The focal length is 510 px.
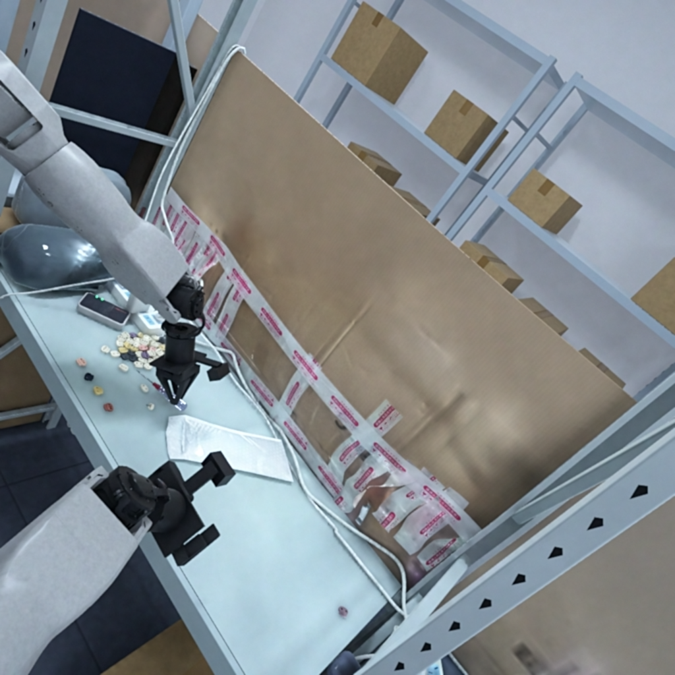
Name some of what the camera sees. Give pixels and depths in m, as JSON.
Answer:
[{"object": "black rectangular slab", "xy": [98, 306], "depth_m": 1.156}, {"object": "white paper packaging", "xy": [200, 443], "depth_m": 1.032}, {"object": "white cables", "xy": [387, 552], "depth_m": 1.079}]

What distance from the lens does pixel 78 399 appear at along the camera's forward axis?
964mm

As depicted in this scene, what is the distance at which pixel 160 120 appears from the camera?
1329mm

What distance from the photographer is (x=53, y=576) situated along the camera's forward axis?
1.489 ft

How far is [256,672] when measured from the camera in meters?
0.776

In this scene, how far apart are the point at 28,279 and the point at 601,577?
4.019 feet

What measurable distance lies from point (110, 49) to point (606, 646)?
5.090ft

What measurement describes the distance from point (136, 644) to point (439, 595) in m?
1.028

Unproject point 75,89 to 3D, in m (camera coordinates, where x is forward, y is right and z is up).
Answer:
(1.179, -0.602, 0.570)

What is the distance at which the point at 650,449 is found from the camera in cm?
45.5

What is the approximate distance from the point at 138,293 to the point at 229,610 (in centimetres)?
55.9

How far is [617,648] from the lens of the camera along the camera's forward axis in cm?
85.4

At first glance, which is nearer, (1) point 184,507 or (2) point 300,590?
(1) point 184,507

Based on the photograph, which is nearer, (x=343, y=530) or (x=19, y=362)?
(x=343, y=530)

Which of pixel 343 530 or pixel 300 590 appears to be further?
pixel 343 530

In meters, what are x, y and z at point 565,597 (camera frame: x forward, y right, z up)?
(0.893, 0.396, -0.453)

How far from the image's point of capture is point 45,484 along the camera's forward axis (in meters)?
1.626

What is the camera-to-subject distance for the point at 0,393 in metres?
1.561
